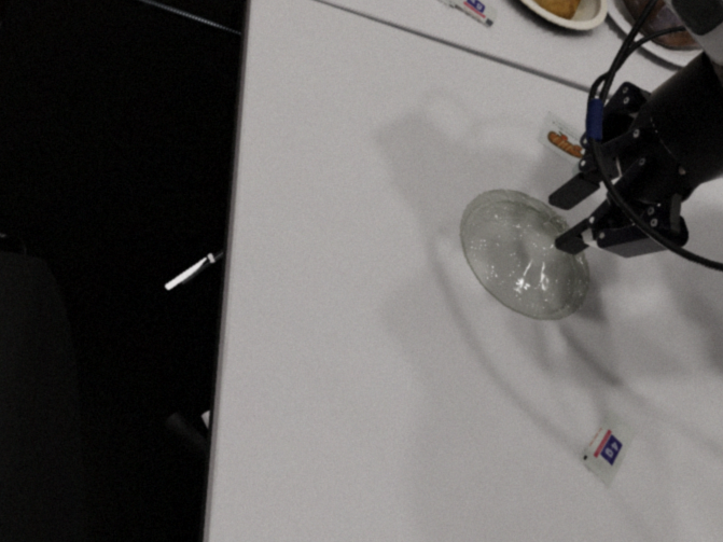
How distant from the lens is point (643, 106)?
0.595 meters

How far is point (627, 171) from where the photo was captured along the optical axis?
0.580 metres

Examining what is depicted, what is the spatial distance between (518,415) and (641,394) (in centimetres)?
12.6

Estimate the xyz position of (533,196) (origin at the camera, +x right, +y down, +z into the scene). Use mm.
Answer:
(152, -65, 733)

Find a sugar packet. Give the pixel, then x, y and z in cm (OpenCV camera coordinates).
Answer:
(469, 2), at (10.8, -26.8, 83.0)

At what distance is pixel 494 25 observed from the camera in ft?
2.753

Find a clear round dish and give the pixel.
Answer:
[528, 277]

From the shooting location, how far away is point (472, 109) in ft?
2.487

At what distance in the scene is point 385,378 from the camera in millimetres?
573

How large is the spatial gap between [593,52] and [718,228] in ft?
0.752

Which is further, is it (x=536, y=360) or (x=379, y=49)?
(x=379, y=49)

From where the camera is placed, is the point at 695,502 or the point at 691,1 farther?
the point at 695,502

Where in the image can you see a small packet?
(617,440)

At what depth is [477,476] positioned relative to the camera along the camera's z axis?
0.566m

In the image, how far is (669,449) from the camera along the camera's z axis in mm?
651

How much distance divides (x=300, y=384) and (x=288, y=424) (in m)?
0.029

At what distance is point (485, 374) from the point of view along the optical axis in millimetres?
612

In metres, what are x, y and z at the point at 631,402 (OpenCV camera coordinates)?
(0.213, 0.103, 0.659)

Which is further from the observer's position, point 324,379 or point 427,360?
point 427,360

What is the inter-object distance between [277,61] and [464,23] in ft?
0.757
